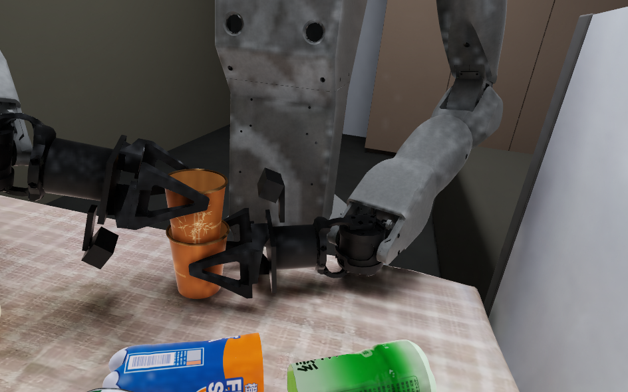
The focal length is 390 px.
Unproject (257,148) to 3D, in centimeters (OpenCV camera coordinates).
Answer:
(-10.1, -8.5, 68.5)

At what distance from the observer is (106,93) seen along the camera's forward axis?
2.068 m

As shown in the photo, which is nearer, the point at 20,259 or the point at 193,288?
the point at 193,288

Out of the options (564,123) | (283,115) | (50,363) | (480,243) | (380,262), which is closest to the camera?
(50,363)

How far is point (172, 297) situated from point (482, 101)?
0.625 m

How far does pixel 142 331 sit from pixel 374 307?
27.7cm

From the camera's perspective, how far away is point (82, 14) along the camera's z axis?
6.006ft

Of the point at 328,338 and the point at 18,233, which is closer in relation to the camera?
the point at 328,338

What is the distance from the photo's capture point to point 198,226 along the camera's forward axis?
17.11 inches

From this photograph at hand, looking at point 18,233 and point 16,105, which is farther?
point 18,233

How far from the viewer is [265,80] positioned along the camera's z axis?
24.07 inches

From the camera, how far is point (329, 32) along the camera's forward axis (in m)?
0.533

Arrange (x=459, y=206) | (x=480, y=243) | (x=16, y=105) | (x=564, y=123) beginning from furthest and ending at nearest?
(x=459, y=206)
(x=480, y=243)
(x=564, y=123)
(x=16, y=105)

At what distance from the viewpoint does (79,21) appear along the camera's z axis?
1.824 metres

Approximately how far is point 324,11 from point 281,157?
251 mm

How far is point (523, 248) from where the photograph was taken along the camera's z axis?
0.610m

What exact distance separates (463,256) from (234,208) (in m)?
0.813

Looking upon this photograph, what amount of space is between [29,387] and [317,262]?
1.040 ft

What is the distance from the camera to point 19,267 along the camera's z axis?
0.502 meters

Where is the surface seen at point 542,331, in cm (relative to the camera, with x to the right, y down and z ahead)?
(29.2, 17.3, 49.4)

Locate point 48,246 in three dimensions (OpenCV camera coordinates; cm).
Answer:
(-38.2, 7.2, 55.3)

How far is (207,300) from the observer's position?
1.578 feet

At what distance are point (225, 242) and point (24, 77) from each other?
5.520 ft
